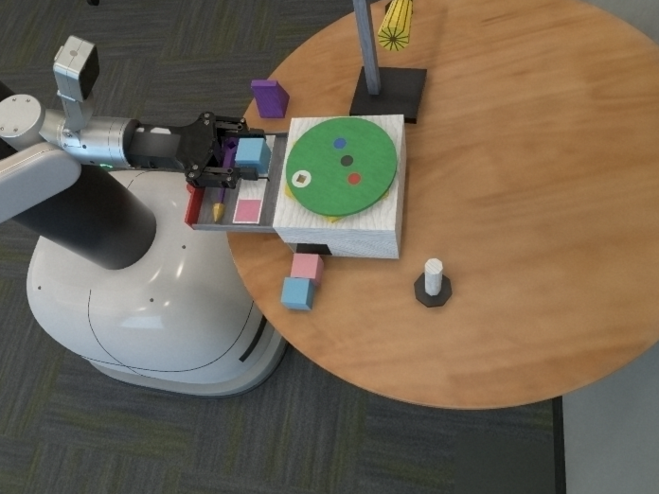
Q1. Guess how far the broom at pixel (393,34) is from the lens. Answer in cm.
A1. 41.6

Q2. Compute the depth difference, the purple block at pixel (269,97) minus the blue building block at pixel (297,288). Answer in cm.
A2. 10.9

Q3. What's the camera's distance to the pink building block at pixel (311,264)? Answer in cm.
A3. 51.2

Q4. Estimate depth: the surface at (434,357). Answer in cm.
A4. 47.6

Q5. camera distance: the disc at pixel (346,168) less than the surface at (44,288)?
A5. Yes.

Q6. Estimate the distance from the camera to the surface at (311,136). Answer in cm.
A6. 49.8

